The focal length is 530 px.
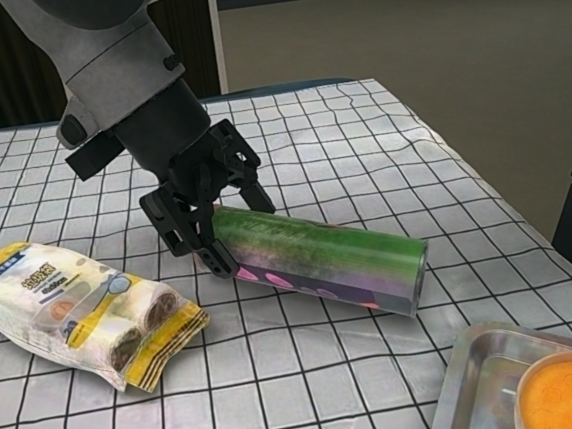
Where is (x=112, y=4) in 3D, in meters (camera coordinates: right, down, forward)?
(-0.098, -0.119, 0.299)

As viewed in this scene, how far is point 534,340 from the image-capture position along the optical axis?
1.377 feet

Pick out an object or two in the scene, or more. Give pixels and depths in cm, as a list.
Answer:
- green chips can (309, 261): 45.3 cm

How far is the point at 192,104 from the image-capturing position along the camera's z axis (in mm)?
440

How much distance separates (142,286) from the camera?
0.447 metres

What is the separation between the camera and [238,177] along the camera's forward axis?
510 mm

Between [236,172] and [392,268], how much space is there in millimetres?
170

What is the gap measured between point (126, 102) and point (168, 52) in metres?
0.056

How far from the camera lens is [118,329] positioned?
0.412 meters

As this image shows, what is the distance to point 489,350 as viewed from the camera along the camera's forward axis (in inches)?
16.81

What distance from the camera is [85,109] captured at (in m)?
0.424

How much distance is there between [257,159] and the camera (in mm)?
531

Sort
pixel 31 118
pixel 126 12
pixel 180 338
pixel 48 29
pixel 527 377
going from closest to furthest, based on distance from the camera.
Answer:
1. pixel 126 12
2. pixel 527 377
3. pixel 48 29
4. pixel 180 338
5. pixel 31 118

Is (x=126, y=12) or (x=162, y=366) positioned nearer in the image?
(x=126, y=12)

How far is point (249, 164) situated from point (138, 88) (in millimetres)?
153

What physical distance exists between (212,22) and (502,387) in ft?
3.239

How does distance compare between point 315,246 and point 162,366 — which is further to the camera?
point 315,246

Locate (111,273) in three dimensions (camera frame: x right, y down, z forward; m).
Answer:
(-0.157, 0.053, 0.467)
